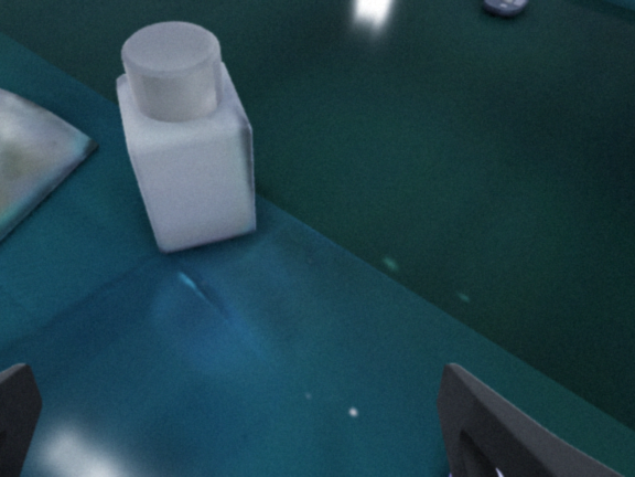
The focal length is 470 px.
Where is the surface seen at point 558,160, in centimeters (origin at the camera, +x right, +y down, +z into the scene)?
(16.1, -5.2, 33.1)

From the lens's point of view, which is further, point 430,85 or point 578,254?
point 430,85

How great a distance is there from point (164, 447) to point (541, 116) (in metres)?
0.331

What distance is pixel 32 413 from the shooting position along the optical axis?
11.0cm

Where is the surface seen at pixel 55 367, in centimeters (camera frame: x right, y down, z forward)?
(-12.2, 6.0, 21.3)

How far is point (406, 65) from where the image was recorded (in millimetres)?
387

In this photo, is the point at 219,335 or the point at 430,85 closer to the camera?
the point at 219,335

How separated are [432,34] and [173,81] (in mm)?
304

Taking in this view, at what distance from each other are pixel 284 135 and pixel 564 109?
0.210 metres

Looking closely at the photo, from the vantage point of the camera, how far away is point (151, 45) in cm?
19.1

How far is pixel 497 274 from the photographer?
0.270 metres

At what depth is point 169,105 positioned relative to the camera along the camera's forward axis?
0.630 feet

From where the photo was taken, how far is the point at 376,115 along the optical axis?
0.346m

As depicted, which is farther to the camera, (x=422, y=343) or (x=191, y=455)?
(x=422, y=343)

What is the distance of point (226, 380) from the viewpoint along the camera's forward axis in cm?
21.7

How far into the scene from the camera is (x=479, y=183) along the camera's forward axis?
312 mm

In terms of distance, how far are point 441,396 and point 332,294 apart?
0.440ft

